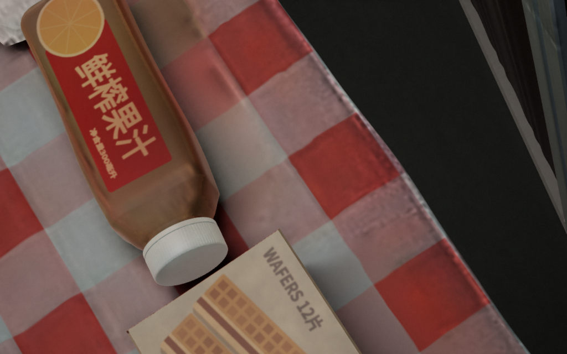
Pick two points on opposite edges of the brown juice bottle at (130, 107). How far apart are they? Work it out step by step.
True size: about 5.5 cm
Opposite edges: (67, 136), (169, 90)
Size in pixels = sqrt((169 - 67)^2 + (136 - 90)^2) = 112 px
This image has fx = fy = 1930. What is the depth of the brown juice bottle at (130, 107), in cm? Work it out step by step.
Depth = focal length * true size / size in pixels = 1930 * 5.5 / 112 = 94.8 cm
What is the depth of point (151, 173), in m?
0.92
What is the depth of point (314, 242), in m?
0.94
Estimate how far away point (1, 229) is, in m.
0.97
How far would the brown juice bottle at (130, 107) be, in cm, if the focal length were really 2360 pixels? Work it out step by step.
Depth = focal length * true size / size in pixels = 2360 * 5.5 / 112 = 115.9 cm
